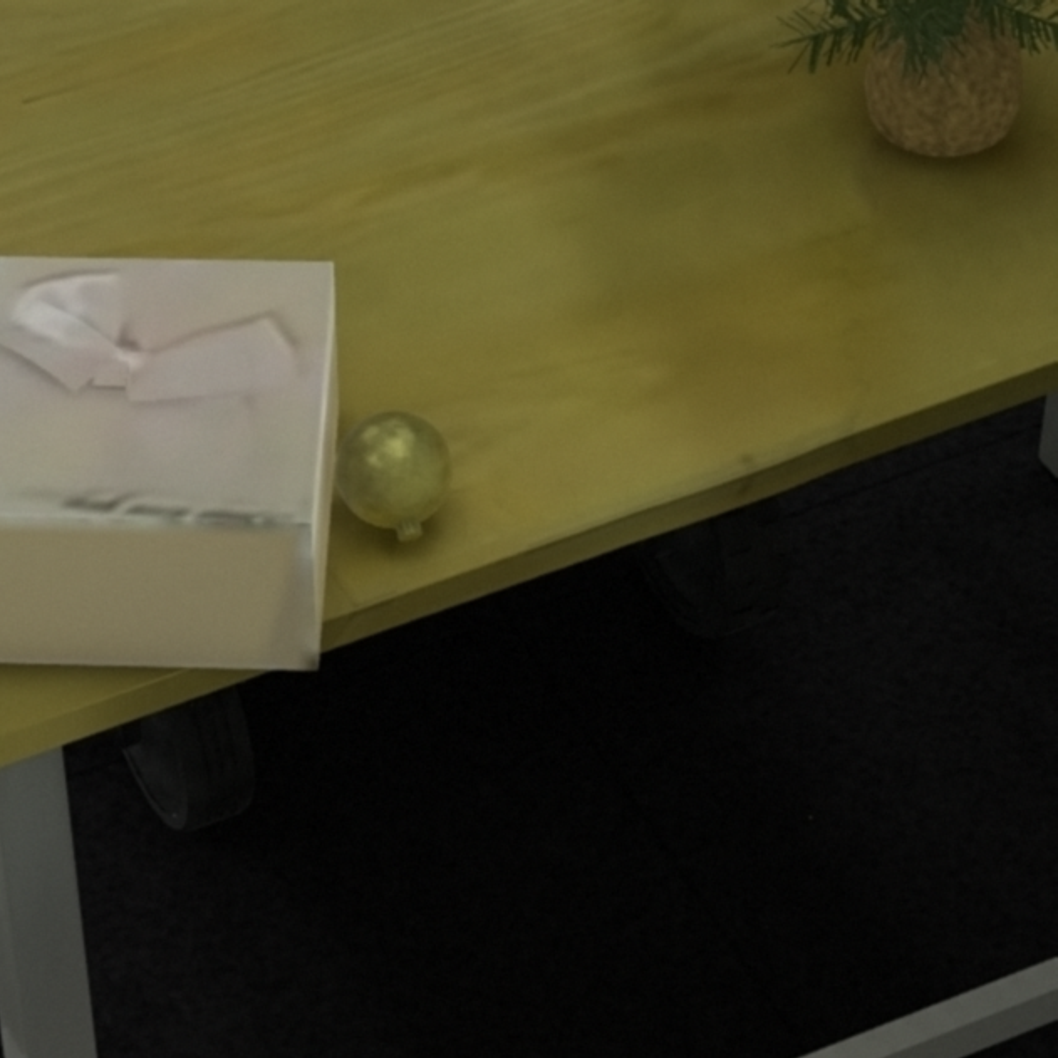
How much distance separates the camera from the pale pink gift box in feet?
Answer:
5 feet
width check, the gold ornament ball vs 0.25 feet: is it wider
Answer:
no
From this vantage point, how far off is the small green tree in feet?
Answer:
6 feet
